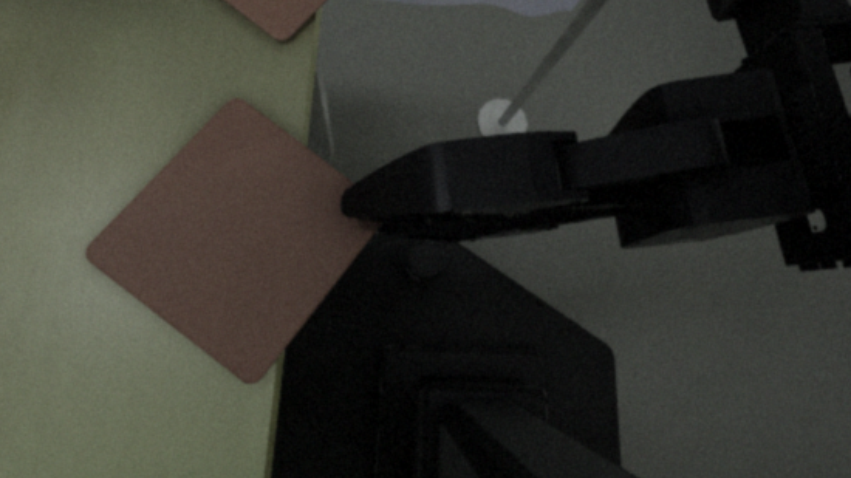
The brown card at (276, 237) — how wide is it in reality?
9.6 centimeters.
